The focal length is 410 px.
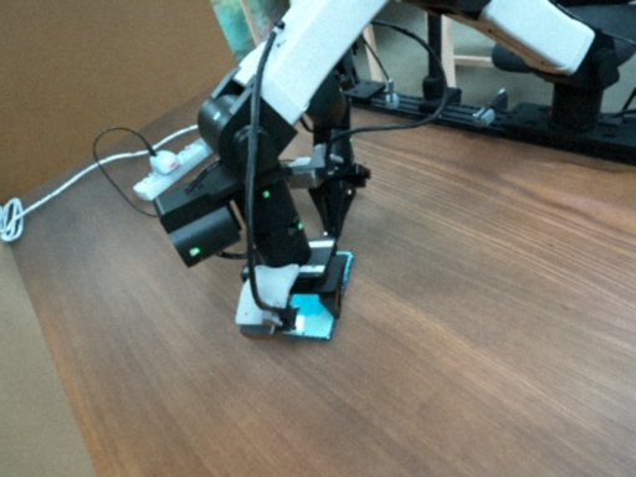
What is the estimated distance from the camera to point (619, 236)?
1.615 ft

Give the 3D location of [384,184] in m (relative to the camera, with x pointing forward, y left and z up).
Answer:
(0.695, -0.112, 0.091)

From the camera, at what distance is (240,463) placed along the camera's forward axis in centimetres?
42.1

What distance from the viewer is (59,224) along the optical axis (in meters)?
0.92

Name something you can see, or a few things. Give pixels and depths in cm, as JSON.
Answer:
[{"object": "white power strip", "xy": [150, 190], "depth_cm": 87.2}, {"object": "white charger plug", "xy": [165, 159], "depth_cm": 87.2}]

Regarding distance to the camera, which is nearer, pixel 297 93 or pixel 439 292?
pixel 297 93

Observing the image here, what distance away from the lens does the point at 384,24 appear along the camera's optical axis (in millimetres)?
555

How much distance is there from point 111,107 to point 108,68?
0.10 metres

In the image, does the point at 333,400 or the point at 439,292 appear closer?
the point at 333,400

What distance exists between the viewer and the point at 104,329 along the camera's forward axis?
0.63 metres

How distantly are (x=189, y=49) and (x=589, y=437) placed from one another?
1.31 metres

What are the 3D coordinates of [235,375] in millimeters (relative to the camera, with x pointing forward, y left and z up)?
(501, 100, -166)

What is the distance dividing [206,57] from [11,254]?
0.78m

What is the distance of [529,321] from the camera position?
1.464 feet

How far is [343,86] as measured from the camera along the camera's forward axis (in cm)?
60.9

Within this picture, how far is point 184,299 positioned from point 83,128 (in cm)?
78.1

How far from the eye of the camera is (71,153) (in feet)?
3.73

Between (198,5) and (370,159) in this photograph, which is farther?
(198,5)
